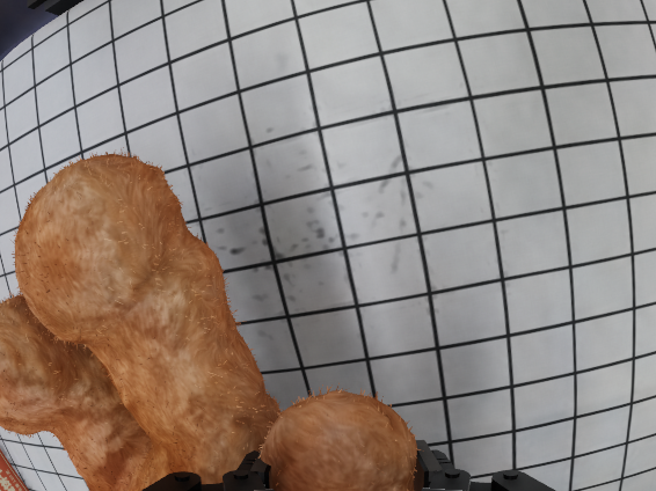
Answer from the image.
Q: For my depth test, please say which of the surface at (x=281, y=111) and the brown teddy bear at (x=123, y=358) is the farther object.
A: Probably the surface at (x=281, y=111).
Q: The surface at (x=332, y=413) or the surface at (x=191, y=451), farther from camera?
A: Probably the surface at (x=191, y=451).
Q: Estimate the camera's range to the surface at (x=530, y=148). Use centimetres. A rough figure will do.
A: Maybe 24 centimeters.
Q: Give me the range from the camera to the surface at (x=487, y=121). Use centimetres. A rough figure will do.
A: It's 24 centimeters away.
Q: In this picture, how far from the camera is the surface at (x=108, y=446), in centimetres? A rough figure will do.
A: The surface at (x=108, y=446) sits about 19 centimeters away.
